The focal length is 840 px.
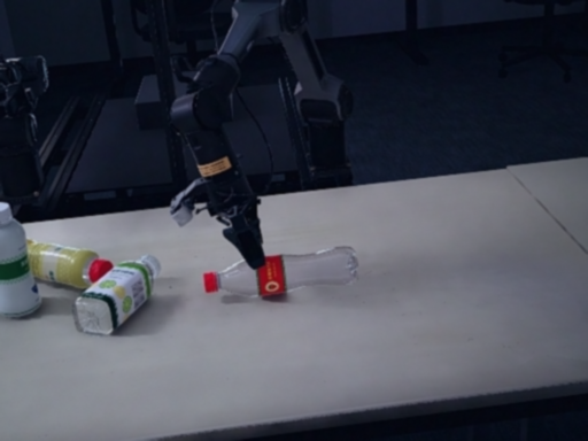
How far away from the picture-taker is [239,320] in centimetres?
121.5

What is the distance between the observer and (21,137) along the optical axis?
5.061 ft

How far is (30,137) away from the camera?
1545mm

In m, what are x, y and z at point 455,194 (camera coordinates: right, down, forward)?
(0.302, -0.048, 1.561)

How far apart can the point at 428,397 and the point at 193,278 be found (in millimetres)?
475

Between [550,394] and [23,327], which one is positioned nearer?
[550,394]

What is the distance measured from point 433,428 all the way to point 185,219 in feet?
1.467

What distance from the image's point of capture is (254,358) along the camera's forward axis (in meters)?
1.124

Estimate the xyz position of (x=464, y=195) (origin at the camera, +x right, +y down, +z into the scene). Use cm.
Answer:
(31.7, -4.6, 155.3)

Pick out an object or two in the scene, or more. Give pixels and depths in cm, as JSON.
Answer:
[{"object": "clear soda bottle", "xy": [284, 267], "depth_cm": 124.5}, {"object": "juice bottle", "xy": [111, 296], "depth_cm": 119.4}]

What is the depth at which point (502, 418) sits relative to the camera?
39.64 inches

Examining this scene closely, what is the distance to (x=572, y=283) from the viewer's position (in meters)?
1.240

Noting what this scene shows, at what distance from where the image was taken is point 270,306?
4.089 ft

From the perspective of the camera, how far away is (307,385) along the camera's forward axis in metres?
1.062

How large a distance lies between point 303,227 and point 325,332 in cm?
34.4

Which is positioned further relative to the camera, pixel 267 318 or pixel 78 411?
pixel 267 318

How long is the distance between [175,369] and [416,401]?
1.065 ft

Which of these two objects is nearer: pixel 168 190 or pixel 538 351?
pixel 538 351
